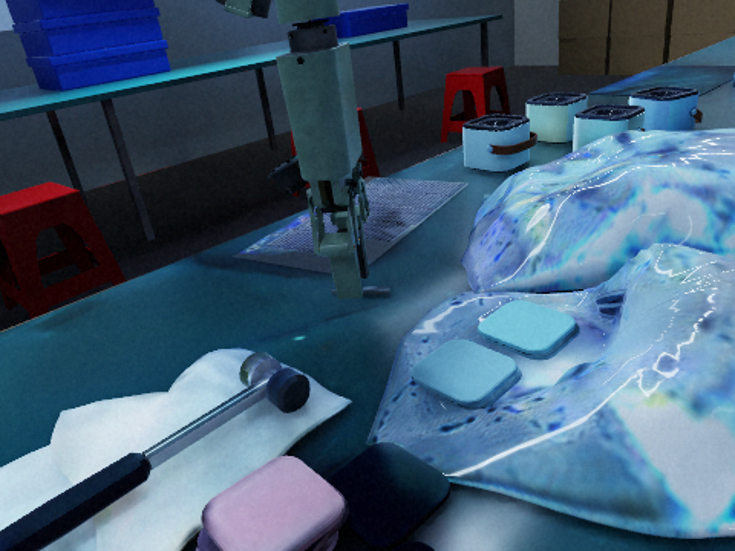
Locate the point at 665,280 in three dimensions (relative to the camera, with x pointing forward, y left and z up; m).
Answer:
(0.421, -0.222, -0.004)

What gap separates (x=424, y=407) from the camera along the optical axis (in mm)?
405

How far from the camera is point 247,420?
418 millimetres

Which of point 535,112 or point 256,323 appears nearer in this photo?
point 256,323

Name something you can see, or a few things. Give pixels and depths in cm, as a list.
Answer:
- light blue rounded square (469, 374): 42.5 cm
- hammer (288, 395): 40.7 cm

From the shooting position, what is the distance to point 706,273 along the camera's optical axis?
0.407 m

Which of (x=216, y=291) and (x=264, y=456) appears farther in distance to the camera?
(x=216, y=291)

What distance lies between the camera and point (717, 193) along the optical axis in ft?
1.639

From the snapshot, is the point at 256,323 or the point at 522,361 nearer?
the point at 522,361

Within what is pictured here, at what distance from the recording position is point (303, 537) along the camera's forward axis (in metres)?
0.297

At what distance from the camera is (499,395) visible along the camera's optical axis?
0.407m

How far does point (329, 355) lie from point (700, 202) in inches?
13.90

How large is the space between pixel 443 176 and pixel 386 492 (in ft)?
2.069

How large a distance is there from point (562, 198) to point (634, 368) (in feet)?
0.738

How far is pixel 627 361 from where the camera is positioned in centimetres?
36.6

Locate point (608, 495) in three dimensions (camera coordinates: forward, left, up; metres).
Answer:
(0.310, -0.132, -0.120)

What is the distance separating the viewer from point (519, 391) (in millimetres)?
412
